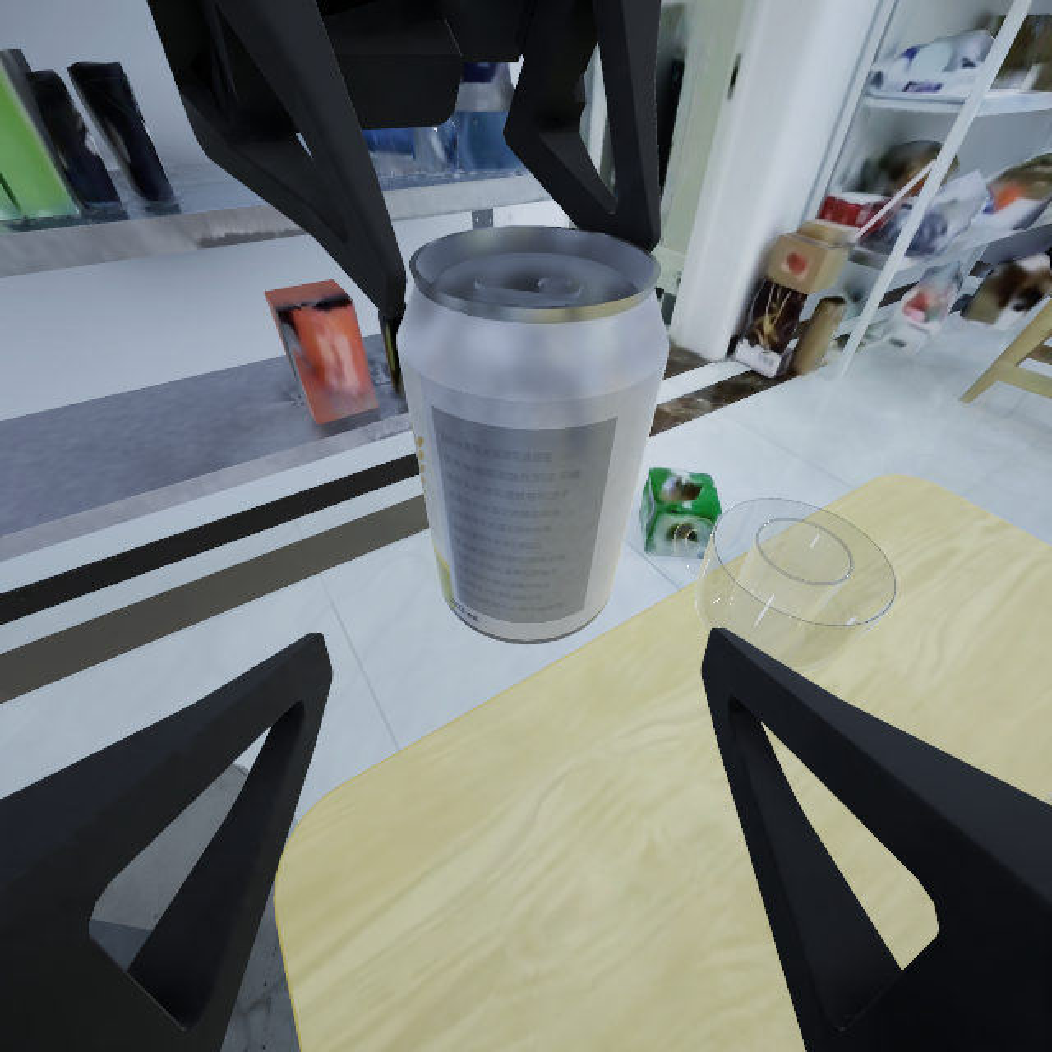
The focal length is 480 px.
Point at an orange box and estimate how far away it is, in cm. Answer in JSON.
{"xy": [319, 359], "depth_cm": 82.9}
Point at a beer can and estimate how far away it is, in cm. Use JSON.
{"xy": [520, 369], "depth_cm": 9.3}
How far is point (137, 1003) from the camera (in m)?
0.06
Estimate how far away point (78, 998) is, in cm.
5.3
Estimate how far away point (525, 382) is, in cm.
9.4
